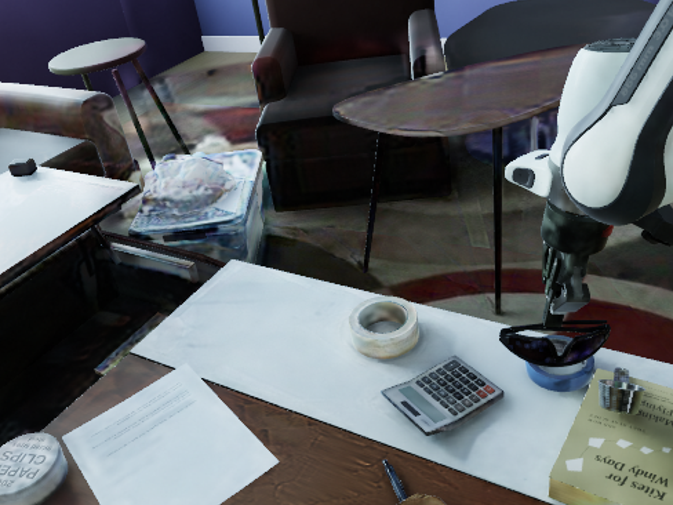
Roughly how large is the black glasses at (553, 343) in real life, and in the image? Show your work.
True size ~ 12.5 cm
Endpoints: (501, 343), (603, 343)
Size in pixels = 603 - 501 = 102 px
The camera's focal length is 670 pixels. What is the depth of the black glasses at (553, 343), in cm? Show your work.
Depth = focal length * true size / size in pixels = 670 * 12.5 / 102 = 82.1 cm
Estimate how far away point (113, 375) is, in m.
1.118
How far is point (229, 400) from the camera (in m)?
1.030
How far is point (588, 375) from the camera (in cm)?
94.7
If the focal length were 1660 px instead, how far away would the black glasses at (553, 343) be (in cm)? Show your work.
Depth = focal length * true size / size in pixels = 1660 * 12.5 / 102 = 203.4 cm
